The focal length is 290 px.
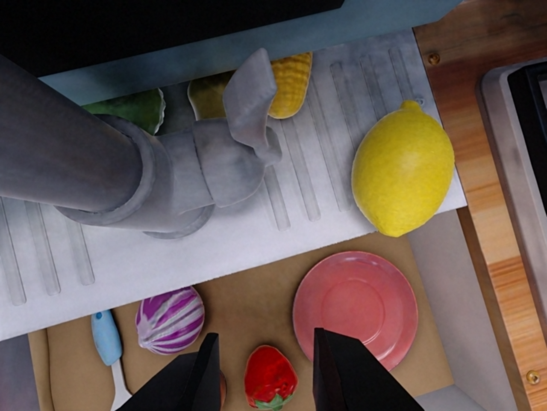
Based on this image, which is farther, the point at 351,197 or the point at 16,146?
the point at 351,197

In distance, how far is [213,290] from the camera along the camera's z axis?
0.823 ft

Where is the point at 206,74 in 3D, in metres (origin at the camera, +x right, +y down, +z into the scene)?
(-0.026, -0.051, 0.115)

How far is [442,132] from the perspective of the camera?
12.9 centimetres

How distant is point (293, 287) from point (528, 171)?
17.4 cm

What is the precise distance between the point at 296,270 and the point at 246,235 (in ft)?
0.333

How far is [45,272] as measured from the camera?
0.156 meters

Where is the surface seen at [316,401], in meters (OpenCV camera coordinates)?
(0.012, 0.054, 0.082)

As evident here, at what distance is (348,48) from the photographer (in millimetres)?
171

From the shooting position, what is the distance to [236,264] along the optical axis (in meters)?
0.161

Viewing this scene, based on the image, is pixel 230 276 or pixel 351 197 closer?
pixel 351 197

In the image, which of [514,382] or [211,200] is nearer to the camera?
[211,200]

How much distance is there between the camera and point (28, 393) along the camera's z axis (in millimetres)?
224

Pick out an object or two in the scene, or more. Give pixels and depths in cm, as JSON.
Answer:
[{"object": "light blue utensil handle", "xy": [103, 320], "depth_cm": 24.0}, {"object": "grey faucet handle", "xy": [228, 147], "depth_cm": 10.5}, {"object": "lemon", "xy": [408, 146], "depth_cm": 12.4}, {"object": "red toy fruit", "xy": [264, 369], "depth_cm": 20.9}]

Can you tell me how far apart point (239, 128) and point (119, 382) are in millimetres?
260

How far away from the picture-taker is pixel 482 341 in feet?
0.627

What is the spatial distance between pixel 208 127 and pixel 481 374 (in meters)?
0.239

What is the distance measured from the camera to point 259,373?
207 mm
